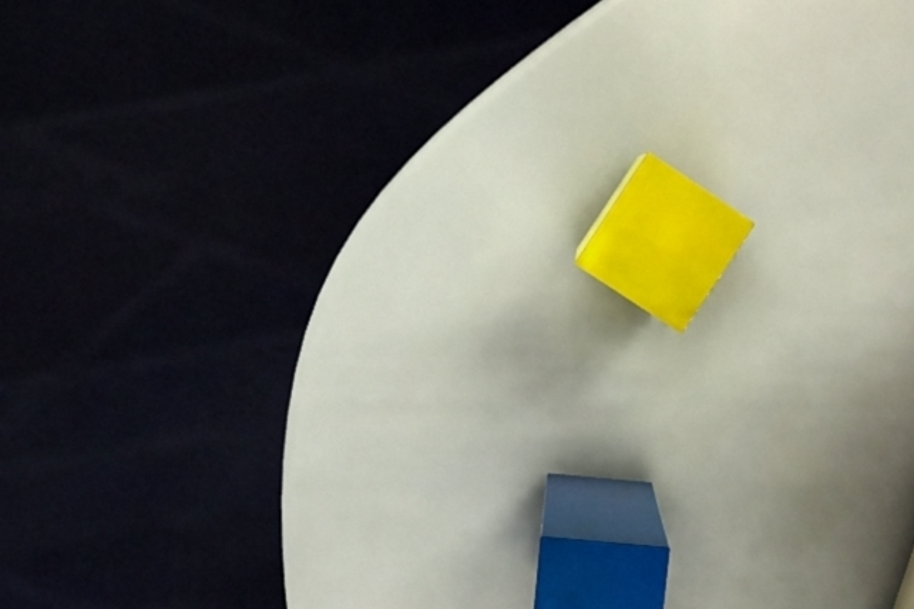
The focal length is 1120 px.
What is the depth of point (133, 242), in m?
1.033
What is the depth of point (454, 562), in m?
0.310
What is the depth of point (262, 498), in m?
1.069
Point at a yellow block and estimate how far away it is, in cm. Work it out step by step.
Position in the image: (645, 256)
Edges: (606, 204), (718, 278)
Apparent size = √((718 − 606)² + (278 − 204)²) = 134 px
Physical size ≈ 3.0 cm
Distance from the camera = focal length × physical size ÷ apparent size = 1120 × 3.0 ÷ 134 = 25.1 cm
